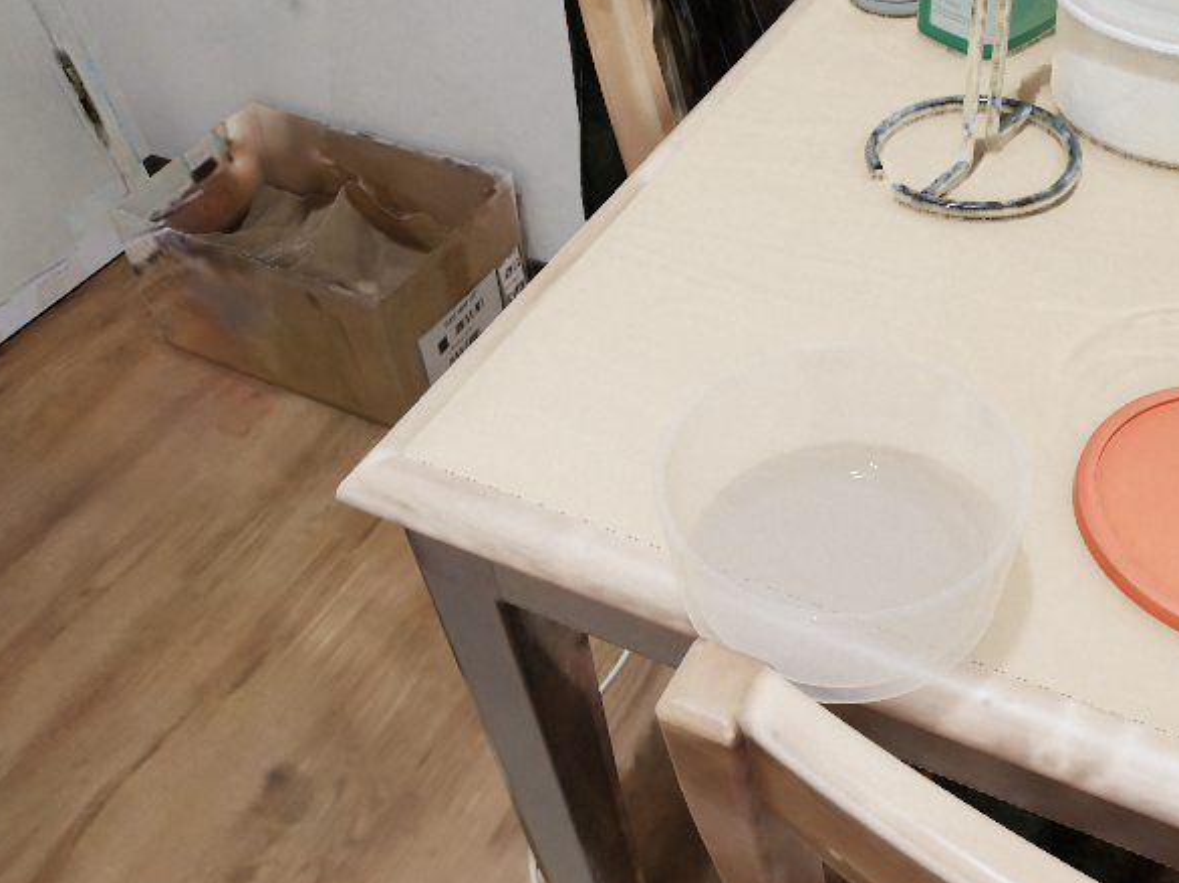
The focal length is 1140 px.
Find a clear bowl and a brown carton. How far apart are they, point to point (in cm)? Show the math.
Clear bowl: pixel (780, 466), depth: about 54.0 cm
Brown carton: pixel (351, 246), depth: about 166.7 cm
Gap in the image plane: about 64.4 cm
Depth gap = 166.7 - 54.0 = 112.7 cm
Straight-line distance = sqrt(gap in the image plane^2 + depth gap^2) = sqrt(64.4^2 + 112.7^2) = 129.8 cm
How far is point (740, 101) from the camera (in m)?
0.798
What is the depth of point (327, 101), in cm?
178.3
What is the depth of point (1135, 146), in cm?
71.2
